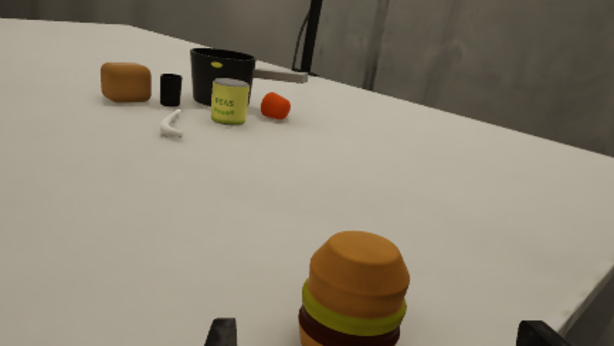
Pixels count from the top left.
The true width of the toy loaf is 2.5 inches.
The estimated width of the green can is 1.8 inches.
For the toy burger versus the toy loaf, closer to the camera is the toy burger.
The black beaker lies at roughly 27.1 inches from the camera.
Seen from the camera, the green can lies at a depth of 25.2 inches.
